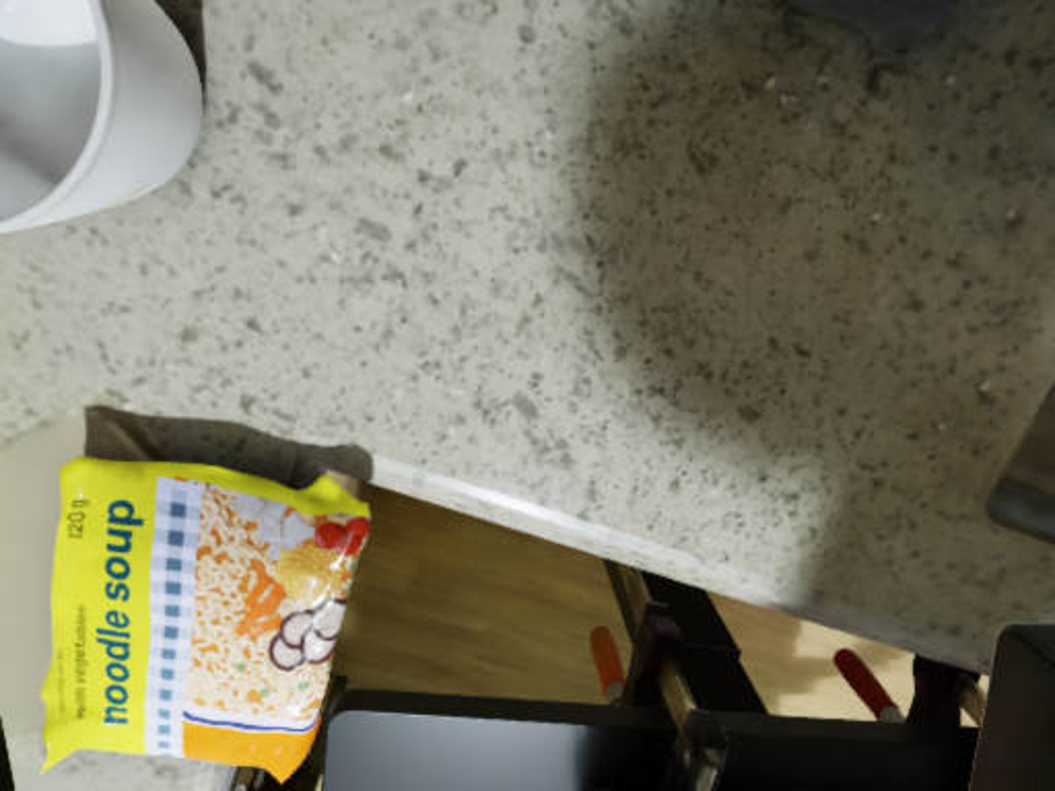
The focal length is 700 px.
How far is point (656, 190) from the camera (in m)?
0.312
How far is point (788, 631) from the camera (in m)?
1.412
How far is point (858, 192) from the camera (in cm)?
31.7
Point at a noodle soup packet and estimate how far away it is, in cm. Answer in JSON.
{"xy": [143, 606], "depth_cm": 31.4}
